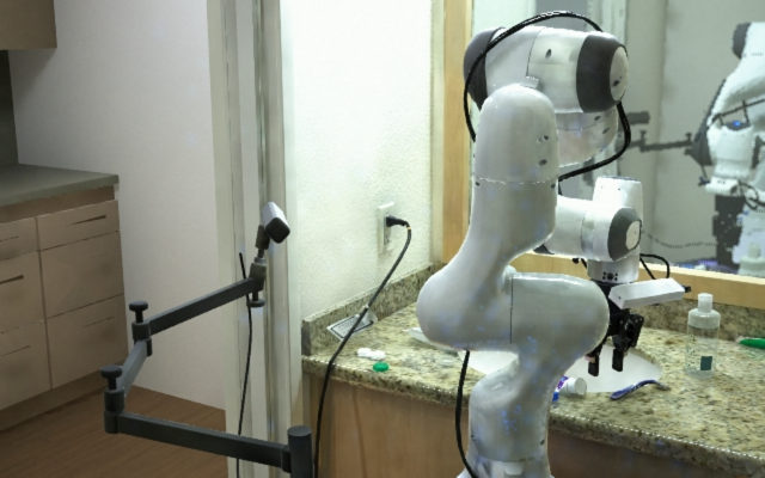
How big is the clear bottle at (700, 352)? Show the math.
True span: about 12.7 cm
Edges: (699, 377), (704, 313)
Span in pixels = sqrt((704 - 699)^2 + (377 - 313)^2) = 64 px
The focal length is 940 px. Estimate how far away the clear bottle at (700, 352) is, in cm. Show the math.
Distance = focal length * true span / span in pixels = 940 * 12.7 / 64 = 186.5 cm
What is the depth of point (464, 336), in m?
1.228
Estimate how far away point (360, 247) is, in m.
2.090
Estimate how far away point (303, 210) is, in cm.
188.7
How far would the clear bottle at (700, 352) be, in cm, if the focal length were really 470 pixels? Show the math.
Distance = focal length * true span / span in pixels = 470 * 12.7 / 64 = 93.3 cm
